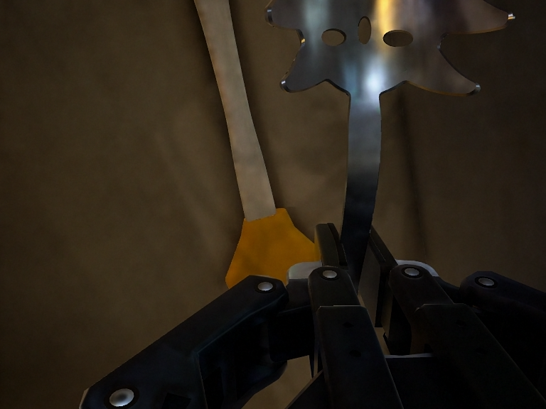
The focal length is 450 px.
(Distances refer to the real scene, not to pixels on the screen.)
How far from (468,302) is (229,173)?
0.172 metres

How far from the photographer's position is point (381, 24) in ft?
0.453

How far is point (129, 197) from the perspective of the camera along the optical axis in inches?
10.20

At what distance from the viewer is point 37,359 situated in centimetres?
29.8

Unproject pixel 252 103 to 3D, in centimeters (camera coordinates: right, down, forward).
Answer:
(-1.2, -5.6, 24.9)

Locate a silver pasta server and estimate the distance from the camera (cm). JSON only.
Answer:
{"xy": [418, 20], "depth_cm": 13.3}

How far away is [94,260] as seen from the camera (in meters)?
0.273

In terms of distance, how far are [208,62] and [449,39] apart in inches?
4.63

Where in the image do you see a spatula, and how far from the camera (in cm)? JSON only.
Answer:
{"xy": [260, 236], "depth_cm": 26.9}

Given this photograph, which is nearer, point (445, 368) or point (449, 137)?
point (445, 368)

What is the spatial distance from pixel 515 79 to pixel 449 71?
2.22 inches

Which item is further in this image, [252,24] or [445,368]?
[252,24]

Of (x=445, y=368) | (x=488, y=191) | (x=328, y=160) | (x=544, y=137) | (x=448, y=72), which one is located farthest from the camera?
(x=328, y=160)

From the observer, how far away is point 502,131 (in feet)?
0.600

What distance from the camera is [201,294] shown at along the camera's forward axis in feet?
0.991

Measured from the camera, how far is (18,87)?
221mm

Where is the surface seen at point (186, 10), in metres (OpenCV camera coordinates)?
(-0.043, -0.096, 0.221)

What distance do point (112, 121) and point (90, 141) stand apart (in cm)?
1.6

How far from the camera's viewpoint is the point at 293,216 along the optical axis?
0.949 feet
